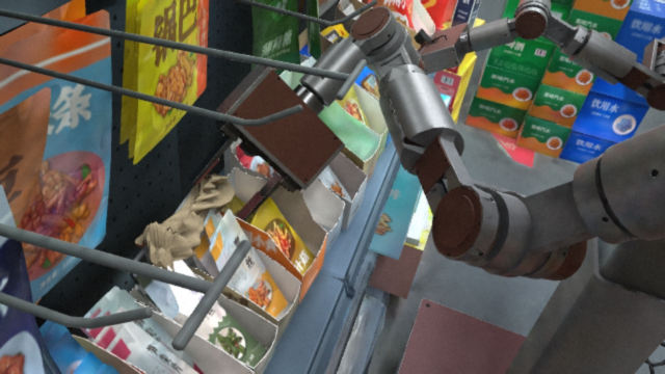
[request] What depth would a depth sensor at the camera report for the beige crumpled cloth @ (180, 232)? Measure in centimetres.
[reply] 62 cm
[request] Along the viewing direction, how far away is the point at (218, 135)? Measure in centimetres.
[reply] 91 cm
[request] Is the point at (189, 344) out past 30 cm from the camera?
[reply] Yes
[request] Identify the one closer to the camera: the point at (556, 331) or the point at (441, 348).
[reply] The point at (556, 331)
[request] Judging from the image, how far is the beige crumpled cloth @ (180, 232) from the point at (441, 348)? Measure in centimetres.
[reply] 94 cm
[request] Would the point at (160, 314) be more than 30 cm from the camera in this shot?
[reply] Yes
